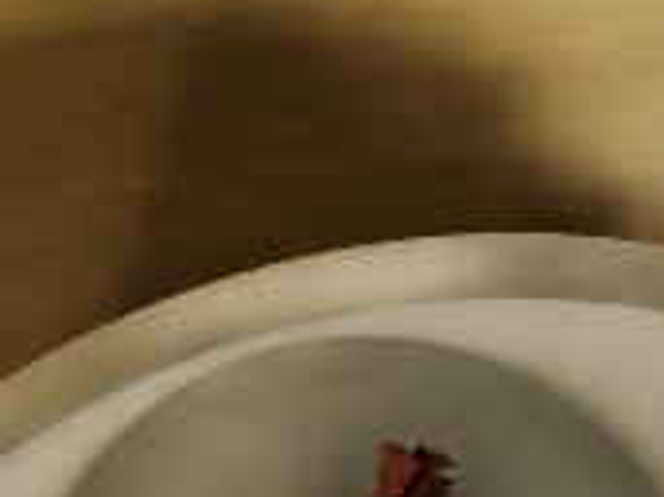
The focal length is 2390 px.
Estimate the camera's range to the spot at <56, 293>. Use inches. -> 8.4
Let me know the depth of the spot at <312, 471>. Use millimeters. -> 208
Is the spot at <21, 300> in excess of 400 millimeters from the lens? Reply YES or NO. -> NO
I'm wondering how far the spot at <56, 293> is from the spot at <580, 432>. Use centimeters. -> 4.8
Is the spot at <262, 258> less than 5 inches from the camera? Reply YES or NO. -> NO
